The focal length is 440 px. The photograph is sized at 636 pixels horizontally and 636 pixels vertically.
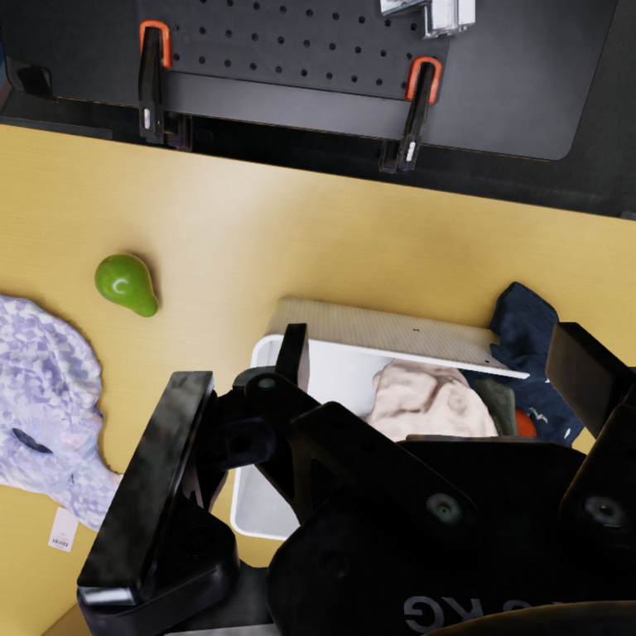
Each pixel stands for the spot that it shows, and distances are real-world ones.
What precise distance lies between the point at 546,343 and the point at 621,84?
1095mm

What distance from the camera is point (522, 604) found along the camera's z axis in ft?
0.207

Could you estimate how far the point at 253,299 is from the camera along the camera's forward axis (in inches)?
24.49

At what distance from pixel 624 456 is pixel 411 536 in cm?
4.4

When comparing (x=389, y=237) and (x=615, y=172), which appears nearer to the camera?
(x=389, y=237)

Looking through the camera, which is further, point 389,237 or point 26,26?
point 389,237

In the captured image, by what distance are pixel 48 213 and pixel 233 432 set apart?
59.9cm

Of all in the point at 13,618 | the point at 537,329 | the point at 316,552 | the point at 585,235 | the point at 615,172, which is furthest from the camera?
the point at 615,172

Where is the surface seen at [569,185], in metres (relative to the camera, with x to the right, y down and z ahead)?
(0.741, -0.390, 1.283)

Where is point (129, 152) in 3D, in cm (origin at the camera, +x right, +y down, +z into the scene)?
(-23.9, -20.9, 55.1)

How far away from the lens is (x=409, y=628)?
62 mm

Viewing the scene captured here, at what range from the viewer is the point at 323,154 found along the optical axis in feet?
4.111

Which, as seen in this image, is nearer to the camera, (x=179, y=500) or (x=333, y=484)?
(x=179, y=500)

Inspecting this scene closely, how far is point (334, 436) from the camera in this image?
8.9cm

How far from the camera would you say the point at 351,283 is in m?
0.613

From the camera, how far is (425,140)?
471mm

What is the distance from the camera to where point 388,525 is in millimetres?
77

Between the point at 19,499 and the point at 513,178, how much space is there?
1.410 meters

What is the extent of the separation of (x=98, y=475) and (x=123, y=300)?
34.2cm

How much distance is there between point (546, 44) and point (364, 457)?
517 mm

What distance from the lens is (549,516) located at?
0.256 feet

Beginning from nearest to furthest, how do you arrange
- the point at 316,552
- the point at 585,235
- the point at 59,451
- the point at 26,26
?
the point at 316,552 < the point at 26,26 < the point at 585,235 < the point at 59,451

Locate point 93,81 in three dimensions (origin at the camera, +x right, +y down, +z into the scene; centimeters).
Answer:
(-23.2, -24.5, 45.0)
